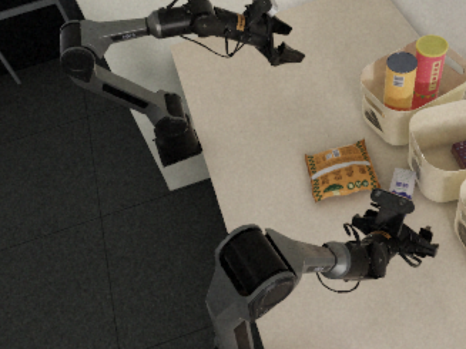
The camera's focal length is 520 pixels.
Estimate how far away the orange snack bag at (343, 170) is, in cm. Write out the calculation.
True size ~ 15.1 cm
Endpoints: (309, 180), (371, 163)
Size in the image = sqrt((371 - 309)**2 + (180 - 163)**2) = 64 px
Depth = focal length * true size / size in the image = 520 * 15.1 / 64 = 122.7 cm
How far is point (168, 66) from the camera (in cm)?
170.5
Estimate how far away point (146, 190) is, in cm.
224.1
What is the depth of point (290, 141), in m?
1.343
